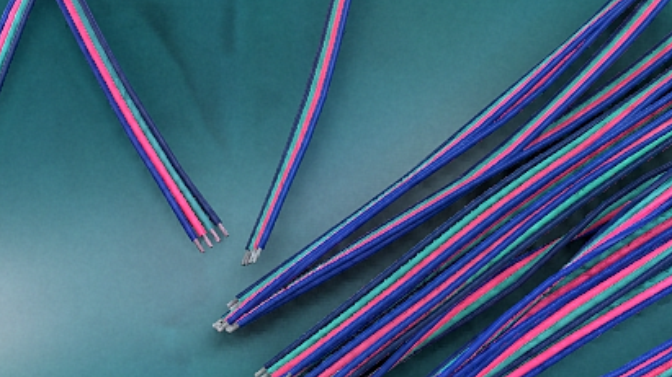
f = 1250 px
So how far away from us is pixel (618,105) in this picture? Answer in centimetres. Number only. 21.4
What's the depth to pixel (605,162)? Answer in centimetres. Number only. 20.7
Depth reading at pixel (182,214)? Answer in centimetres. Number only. 21.3
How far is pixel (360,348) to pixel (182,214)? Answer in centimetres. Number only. 4.0
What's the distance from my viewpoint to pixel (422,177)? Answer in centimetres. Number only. 21.0
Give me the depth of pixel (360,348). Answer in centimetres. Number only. 19.7
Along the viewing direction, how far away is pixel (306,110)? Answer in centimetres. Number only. 21.9
